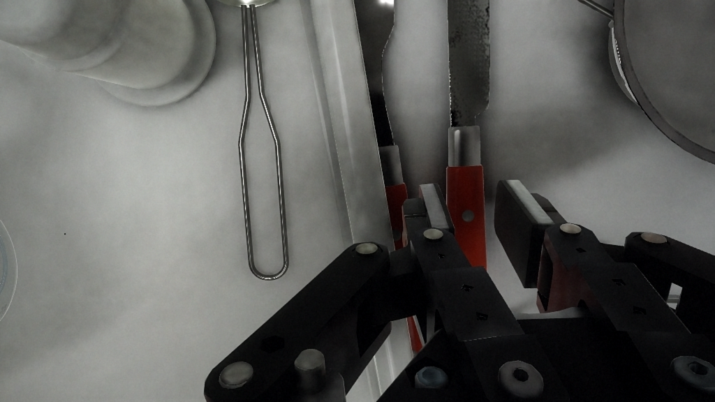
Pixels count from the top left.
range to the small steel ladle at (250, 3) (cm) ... 17.0
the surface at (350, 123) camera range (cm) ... 15.3
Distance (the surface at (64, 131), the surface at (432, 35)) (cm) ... 14.7
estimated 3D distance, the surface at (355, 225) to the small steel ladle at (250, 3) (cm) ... 9.1
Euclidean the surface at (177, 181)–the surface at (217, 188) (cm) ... 1.6
